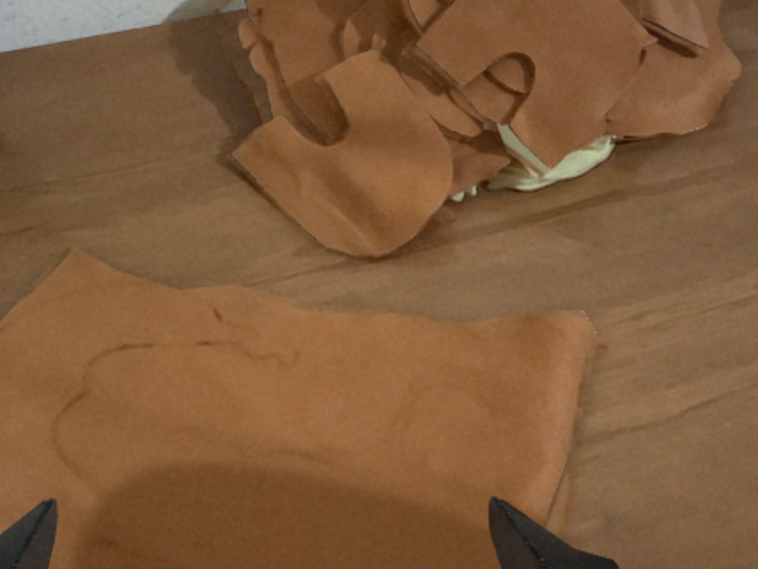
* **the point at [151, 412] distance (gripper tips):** 0.269 metres.
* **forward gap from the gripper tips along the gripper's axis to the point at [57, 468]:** 0.224 metres.
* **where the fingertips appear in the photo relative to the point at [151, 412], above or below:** Below.
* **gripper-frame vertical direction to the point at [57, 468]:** Down.
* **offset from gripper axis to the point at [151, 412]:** Left by 0.049 metres and down by 0.093 metres.
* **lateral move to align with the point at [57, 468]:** Left by 0.089 metres.
